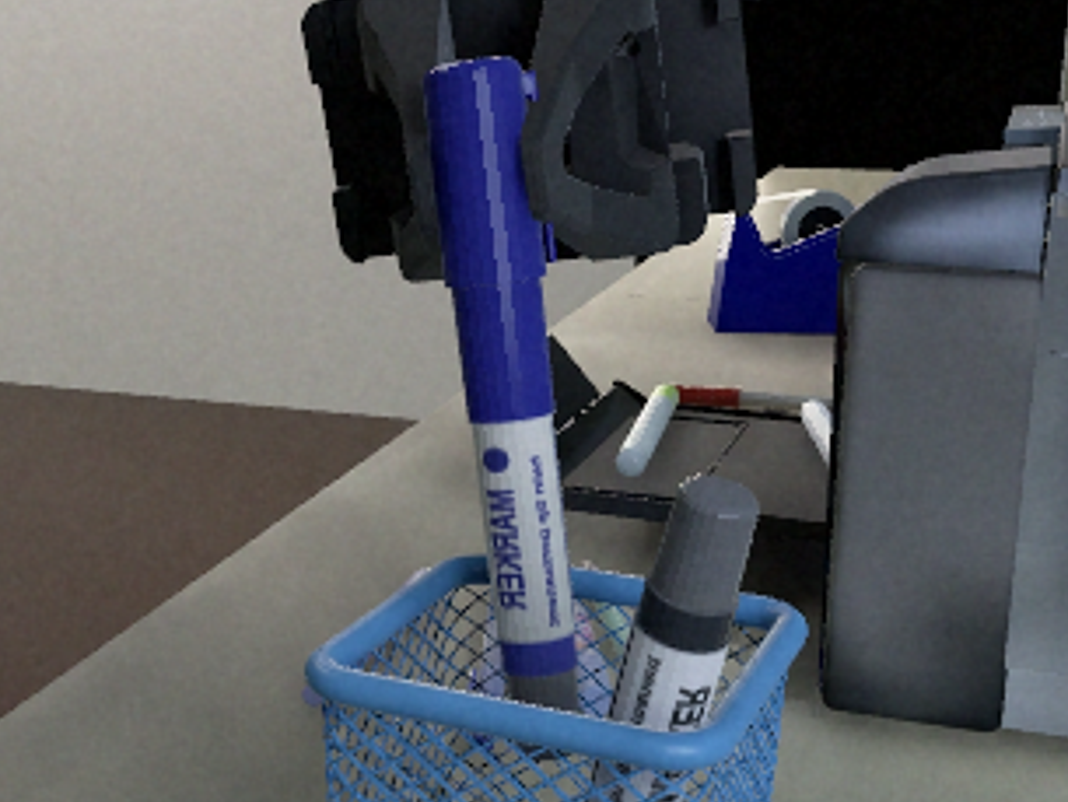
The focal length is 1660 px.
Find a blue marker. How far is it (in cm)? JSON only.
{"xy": [537, 562], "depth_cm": 32.3}
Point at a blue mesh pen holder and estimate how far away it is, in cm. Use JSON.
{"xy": [407, 698], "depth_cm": 28.6}
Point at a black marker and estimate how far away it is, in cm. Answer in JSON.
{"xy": [698, 541], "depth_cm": 25.7}
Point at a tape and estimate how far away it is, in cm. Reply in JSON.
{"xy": [800, 211], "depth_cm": 113.1}
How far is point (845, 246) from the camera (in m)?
0.477
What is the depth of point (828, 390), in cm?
97.2
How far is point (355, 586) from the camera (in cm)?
63.6
